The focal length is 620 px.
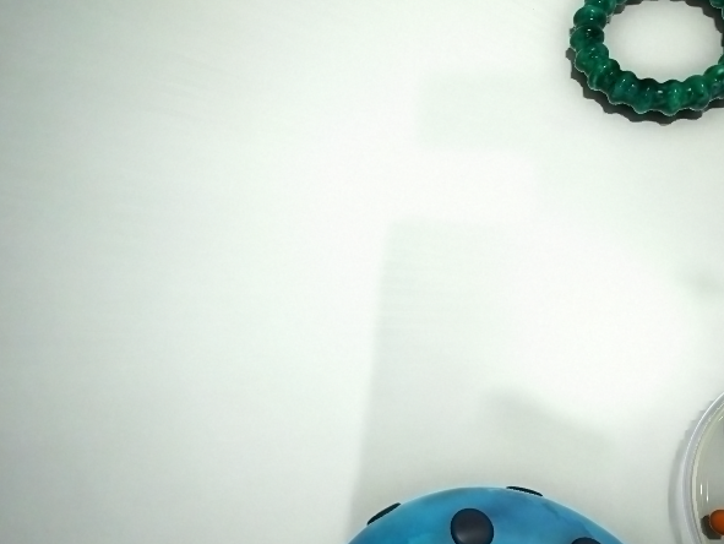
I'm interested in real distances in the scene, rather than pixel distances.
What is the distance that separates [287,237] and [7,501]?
0.142 metres

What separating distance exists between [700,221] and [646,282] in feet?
0.092

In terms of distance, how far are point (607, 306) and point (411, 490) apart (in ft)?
0.289

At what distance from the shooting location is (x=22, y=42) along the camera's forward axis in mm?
302

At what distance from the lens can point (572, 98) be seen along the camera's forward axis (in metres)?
0.232

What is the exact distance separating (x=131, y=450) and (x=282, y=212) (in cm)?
10.4

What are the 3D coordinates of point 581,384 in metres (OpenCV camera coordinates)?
(0.070, 0.036, 0.200)

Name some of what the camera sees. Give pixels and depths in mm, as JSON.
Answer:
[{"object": "dark green ring", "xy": [670, 97], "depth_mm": 212}]

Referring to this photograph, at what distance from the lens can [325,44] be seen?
263 millimetres

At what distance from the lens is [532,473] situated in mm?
195

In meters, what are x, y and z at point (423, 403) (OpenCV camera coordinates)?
(0.021, 0.044, 0.208)

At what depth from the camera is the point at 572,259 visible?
0.699 feet

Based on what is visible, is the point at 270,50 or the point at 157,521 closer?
the point at 157,521

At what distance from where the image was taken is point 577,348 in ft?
0.668

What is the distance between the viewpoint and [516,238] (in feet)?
0.721

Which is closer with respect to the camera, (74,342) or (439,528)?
(439,528)

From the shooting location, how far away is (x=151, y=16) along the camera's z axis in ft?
0.949
